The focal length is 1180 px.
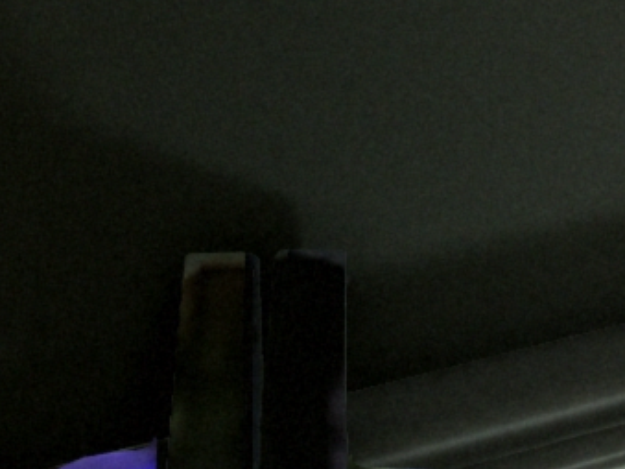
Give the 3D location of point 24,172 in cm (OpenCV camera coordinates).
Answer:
(-2.8, -0.6, 11.5)

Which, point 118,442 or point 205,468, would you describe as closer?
point 205,468

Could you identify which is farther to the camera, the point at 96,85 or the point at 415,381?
the point at 415,381

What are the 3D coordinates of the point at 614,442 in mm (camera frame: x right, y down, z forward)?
(33, 23, 129)

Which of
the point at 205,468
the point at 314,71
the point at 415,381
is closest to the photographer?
the point at 205,468

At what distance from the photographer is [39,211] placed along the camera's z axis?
0.385 ft

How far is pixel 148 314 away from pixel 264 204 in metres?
0.018

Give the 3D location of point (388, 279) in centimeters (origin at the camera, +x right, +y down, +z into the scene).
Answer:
(0.9, 0.5, 13.5)

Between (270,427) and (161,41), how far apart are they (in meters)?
0.038

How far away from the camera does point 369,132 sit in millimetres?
124

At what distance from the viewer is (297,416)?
0.103 meters

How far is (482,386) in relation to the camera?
0.137m

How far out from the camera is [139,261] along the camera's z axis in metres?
0.124

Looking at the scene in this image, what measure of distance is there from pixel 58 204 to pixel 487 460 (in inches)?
2.10

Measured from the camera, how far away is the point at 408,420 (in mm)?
133

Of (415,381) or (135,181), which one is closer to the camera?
(135,181)

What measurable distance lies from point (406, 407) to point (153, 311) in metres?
0.031

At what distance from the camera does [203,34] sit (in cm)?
11.3

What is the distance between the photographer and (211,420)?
10.2 cm

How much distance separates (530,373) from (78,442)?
0.173 feet

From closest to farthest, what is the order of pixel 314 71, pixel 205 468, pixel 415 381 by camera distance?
1. pixel 205 468
2. pixel 314 71
3. pixel 415 381

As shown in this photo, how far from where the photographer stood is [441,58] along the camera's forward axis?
0.122 meters

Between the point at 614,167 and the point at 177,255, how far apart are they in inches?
2.02
